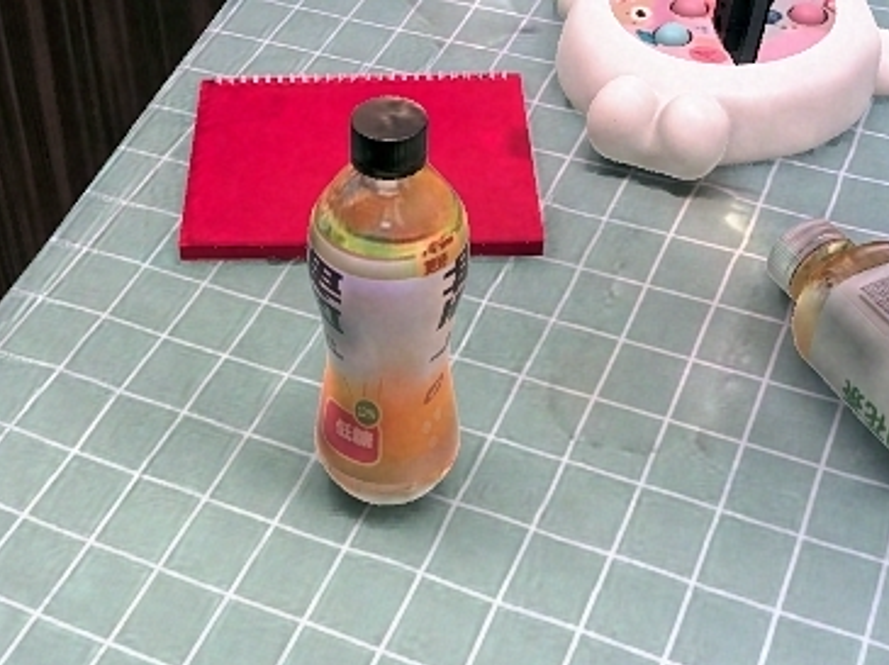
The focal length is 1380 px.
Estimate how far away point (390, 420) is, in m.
0.618
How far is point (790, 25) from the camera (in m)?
0.847
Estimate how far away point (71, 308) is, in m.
0.779
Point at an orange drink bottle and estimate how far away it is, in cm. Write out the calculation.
Pixel: (376, 235)
Opposite edges: (323, 332), (453, 332)
Size in pixels = 453 - 323 = 130 px
Physical size ≈ 5.5 cm
Distance = focal length * physical size / size in pixels = 1380 * 5.5 / 130 = 58.4 cm
